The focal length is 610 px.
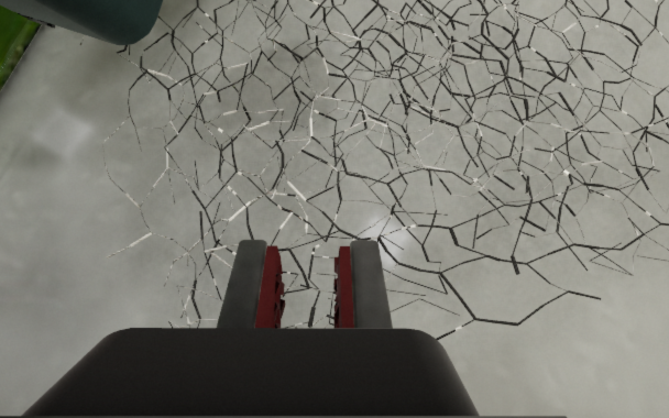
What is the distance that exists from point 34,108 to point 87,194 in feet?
0.12

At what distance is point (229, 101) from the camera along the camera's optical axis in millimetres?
190

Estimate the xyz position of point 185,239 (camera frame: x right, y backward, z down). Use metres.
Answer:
(-0.042, -0.169, 0.008)

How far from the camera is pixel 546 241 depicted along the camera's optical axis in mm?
172

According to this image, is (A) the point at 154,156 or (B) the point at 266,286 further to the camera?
(A) the point at 154,156

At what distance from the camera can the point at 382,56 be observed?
0.658 ft

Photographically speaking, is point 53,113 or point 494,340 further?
point 53,113

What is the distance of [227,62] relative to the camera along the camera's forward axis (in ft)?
0.65

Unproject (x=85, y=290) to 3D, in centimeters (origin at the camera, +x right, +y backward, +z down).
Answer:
(-6.6, -16.1, 2.2)

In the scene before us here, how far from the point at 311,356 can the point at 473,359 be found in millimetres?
130

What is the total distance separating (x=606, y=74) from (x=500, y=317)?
0.09 metres

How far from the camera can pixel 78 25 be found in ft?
0.42

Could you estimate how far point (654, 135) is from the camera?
181 mm

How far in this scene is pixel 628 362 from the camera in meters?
0.16

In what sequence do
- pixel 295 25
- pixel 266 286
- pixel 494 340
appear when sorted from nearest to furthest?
1. pixel 266 286
2. pixel 494 340
3. pixel 295 25

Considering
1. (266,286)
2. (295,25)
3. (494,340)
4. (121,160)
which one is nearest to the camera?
(266,286)

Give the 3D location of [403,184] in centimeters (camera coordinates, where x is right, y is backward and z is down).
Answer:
(2.0, -17.9, -0.7)

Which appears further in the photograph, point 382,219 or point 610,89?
point 610,89

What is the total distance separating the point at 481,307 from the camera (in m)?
0.16

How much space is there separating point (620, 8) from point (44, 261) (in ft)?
0.67

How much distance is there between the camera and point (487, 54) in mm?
202
